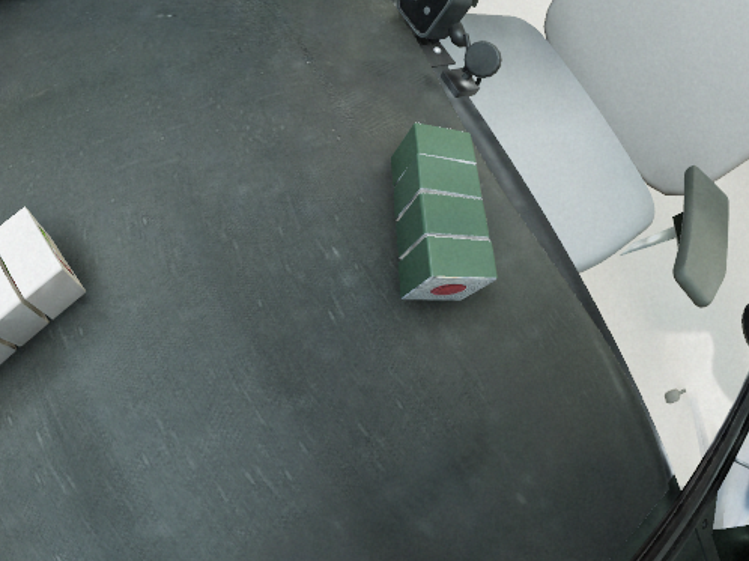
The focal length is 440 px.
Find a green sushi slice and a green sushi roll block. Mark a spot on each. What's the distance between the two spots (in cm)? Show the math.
Green sushi slice: at (415, 221), depth ≈ 21.8 cm
Green sushi roll block: at (444, 260), depth ≈ 20.2 cm
Difference in the image plane ≈ 2.2 cm
Depth difference = 21.8 - 20.2 = 1.6 cm
Straight-line distance = √(difference in the image plane² + depth difference²) = √(2.2² + 1.6²) = 2.7 cm
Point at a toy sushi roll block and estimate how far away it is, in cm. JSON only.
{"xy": [39, 271], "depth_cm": 14.3}
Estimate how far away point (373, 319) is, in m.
0.220
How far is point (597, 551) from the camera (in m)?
0.195
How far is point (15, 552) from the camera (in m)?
0.114
